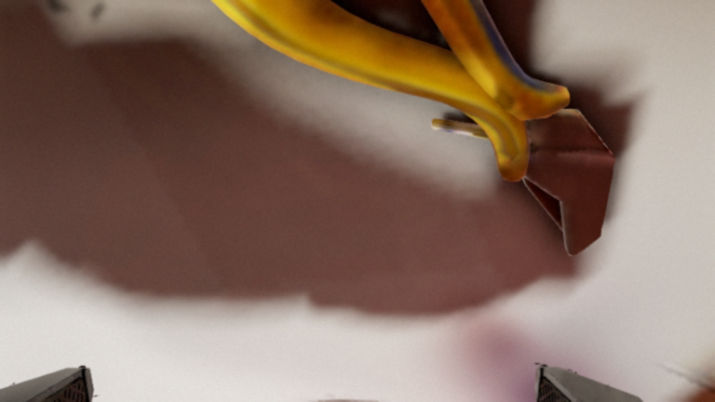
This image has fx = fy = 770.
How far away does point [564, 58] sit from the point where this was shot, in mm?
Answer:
161mm
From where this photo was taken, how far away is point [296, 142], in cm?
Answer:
17.0cm
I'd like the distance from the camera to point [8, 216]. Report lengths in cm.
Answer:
17.8cm
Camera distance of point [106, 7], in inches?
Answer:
6.1in
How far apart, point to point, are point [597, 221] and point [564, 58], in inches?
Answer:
1.4in
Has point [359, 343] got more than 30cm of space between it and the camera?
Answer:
No
